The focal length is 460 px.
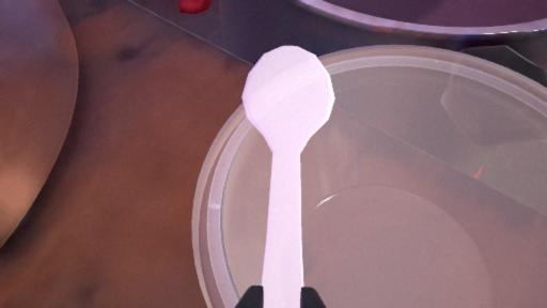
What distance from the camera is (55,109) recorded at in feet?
0.714

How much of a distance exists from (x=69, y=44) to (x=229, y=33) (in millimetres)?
183

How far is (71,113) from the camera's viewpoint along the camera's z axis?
0.770ft

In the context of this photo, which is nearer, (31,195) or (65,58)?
(31,195)

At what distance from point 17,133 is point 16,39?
38mm

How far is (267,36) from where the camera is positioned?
347 mm

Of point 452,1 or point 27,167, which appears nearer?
point 27,167

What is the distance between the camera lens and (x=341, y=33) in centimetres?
30.0

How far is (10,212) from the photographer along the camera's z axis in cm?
19.6

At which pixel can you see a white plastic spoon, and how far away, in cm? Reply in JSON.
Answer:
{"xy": [291, 104], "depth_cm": 14.6}

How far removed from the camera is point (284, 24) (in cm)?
32.3

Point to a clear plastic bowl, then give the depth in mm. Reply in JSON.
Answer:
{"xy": [221, 270], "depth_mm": 133}

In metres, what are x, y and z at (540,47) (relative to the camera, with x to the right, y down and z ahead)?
(0.180, -0.072, 0.308)

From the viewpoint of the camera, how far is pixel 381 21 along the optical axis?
28.0cm

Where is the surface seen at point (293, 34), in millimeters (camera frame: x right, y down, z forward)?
(14, -85, 324)

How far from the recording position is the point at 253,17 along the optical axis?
34.6 centimetres

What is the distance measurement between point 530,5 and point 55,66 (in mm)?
410

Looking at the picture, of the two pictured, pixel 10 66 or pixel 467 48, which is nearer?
pixel 10 66

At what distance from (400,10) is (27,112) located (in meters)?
0.334
